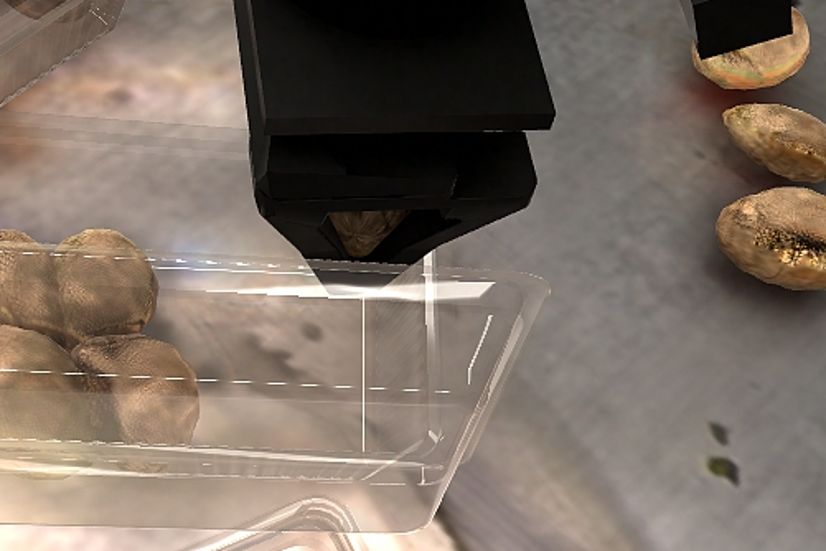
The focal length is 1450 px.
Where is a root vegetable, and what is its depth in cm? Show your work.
Position in the image: (805, 141)
Edge pixels: (769, 170), (797, 108)
Span in the image = sqrt((797 - 769)^2 + (170 - 108)^2) = 68 px
True span: about 2.6 cm
Depth = focal length * true span / span in the image = 1450 * 2.6 / 68 = 55.4 cm
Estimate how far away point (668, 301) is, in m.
0.530
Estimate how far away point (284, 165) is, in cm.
32.5
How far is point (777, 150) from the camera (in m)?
0.547
